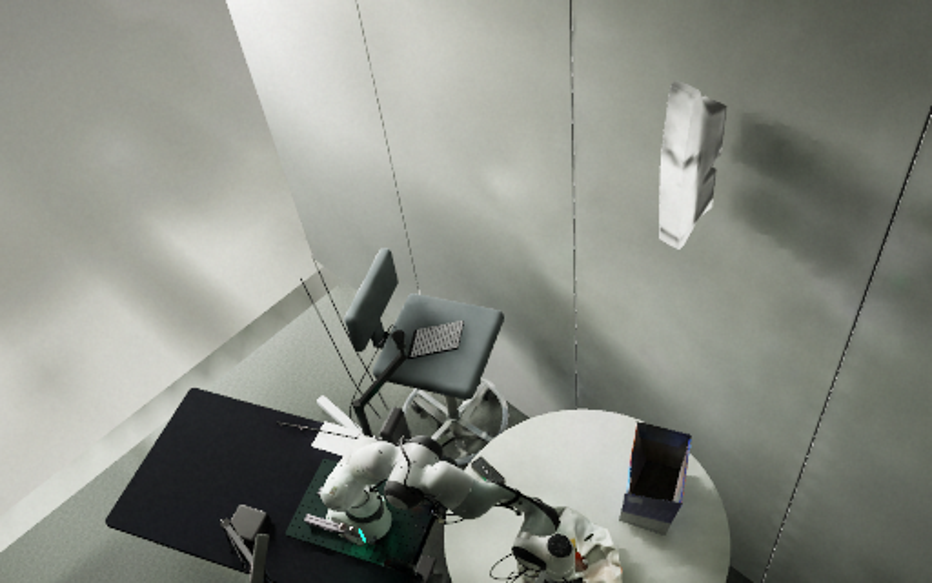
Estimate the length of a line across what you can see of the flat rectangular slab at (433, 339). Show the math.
Actual size ≈ 21.8 cm
Edges: (409, 345), (462, 334)
Size in pixels = √((462 − 409)² + (345 − 334)²) = 54 px
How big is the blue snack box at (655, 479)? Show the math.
Actual size ≈ 32.5 cm
Edges: (647, 529), (664, 428)
Size in pixels = √((664 − 647)² + (529 − 428)²) = 102 px
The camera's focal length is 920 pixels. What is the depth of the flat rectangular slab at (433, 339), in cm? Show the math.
Depth = focal length × actual size ÷ size in pixels = 920 × 21.8 ÷ 54 = 371.4 cm
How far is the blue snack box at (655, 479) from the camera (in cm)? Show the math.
Depth = focal length × actual size ÷ size in pixels = 920 × 32.5 ÷ 102 = 293.1 cm
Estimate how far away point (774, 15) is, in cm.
206.7
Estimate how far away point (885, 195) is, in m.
2.154
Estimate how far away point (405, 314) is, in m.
3.881
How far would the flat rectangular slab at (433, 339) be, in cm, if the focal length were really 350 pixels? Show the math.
Depth = focal length × actual size ÷ size in pixels = 350 × 21.8 ÷ 54 = 141.3 cm
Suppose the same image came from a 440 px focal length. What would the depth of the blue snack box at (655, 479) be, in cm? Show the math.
Depth = focal length × actual size ÷ size in pixels = 440 × 32.5 ÷ 102 = 140.2 cm
